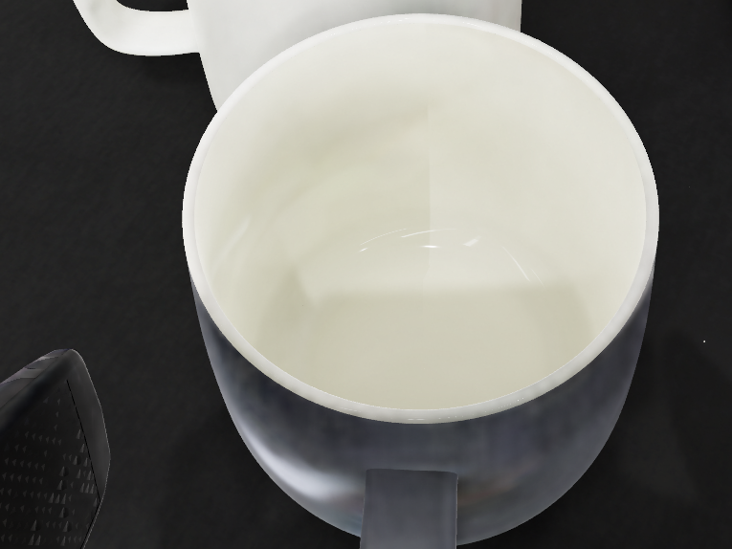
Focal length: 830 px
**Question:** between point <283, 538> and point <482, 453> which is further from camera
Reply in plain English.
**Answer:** Seen from the camera, of point <283, 538> and point <482, 453> the further one is point <283, 538>.

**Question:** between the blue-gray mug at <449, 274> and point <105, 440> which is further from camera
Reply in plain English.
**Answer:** Seen from the camera, of the blue-gray mug at <449, 274> and point <105, 440> the further one is the blue-gray mug at <449, 274>.

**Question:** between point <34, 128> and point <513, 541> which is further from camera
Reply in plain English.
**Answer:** Seen from the camera, of point <34, 128> and point <513, 541> the further one is point <34, 128>.

